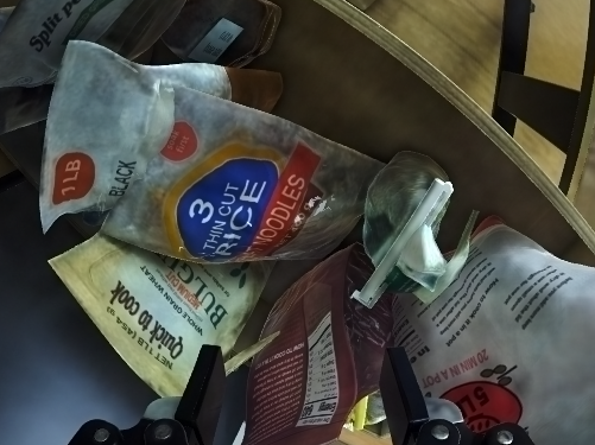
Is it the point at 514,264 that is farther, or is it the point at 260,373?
the point at 260,373

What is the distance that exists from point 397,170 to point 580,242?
21.5 cm

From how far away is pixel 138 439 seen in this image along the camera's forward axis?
0.271 feet

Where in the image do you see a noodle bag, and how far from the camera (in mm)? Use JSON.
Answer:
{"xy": [202, 179], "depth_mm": 231}

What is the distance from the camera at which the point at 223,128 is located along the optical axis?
0.219 m

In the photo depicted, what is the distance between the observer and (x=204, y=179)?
231 millimetres

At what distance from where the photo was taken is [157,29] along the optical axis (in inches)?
7.04

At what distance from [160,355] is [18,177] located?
0.319 m

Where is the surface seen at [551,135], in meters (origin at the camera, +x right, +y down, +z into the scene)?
(0.453, -0.150, 0.501)

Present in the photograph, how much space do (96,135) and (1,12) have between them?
140mm

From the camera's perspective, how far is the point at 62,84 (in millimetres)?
144

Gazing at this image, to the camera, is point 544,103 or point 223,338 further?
point 544,103

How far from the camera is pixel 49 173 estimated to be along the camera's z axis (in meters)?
0.176

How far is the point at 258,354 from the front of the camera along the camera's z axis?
332 mm

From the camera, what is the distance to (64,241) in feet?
1.131

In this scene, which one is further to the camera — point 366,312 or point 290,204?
point 366,312

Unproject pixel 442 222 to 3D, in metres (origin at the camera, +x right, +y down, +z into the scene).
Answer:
(0.137, 0.001, 0.316)

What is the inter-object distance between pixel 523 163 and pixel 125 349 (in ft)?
0.982
